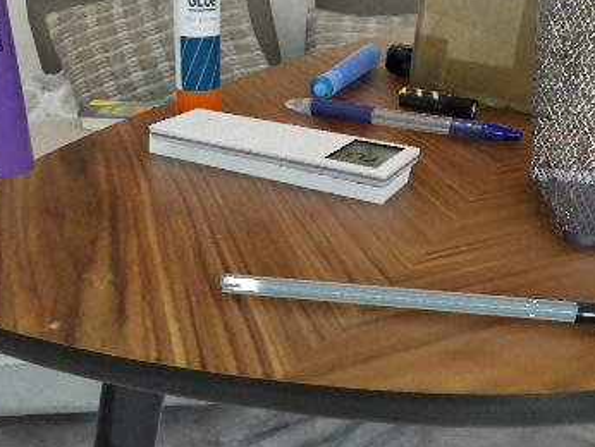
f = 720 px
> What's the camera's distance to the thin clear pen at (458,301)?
236 mm
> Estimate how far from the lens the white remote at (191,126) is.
370 mm
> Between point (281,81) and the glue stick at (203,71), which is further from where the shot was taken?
point (281,81)
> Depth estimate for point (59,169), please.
354 mm
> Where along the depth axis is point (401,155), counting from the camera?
338 mm
